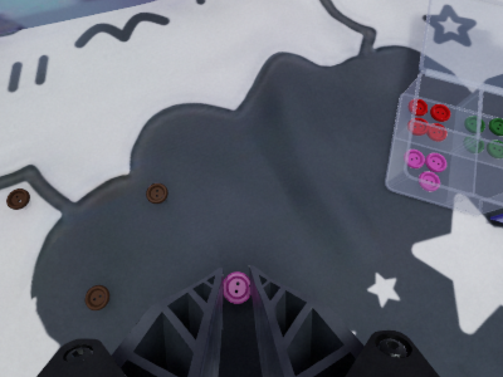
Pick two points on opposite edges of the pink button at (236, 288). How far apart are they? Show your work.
Actual span ≈ 1.1 cm
Edges: (236, 271), (236, 303)
Span in the image = 303 − 271 = 32 px
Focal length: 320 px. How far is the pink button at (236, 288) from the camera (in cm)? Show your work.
Depth = focal length × actual span / span in the image = 320 × 1.1 / 32 = 11.0 cm
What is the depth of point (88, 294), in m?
0.150
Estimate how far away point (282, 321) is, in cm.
8.9
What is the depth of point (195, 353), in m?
0.064
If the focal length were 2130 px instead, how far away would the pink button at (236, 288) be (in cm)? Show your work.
Depth = focal length × actual span / span in the image = 2130 × 1.1 / 32 = 73.2 cm
